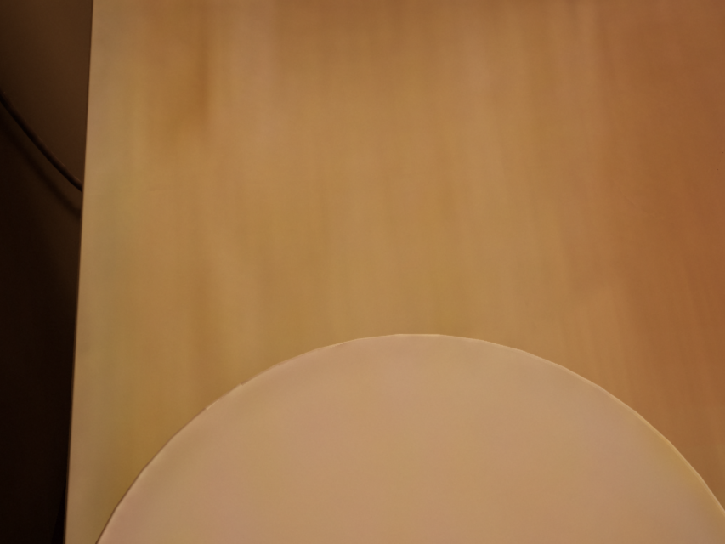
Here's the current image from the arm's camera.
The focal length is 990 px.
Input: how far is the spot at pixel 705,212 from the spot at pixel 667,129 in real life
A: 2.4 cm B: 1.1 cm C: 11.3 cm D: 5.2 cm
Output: A: 2.4 cm
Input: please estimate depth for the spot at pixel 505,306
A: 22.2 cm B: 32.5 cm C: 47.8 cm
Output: A: 22.2 cm
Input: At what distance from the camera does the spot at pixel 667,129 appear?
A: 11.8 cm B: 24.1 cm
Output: B: 24.1 cm
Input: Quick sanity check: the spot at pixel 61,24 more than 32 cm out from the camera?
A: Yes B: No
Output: A: Yes
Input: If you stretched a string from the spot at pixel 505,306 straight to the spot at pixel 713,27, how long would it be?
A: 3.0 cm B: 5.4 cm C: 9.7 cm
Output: C: 9.7 cm
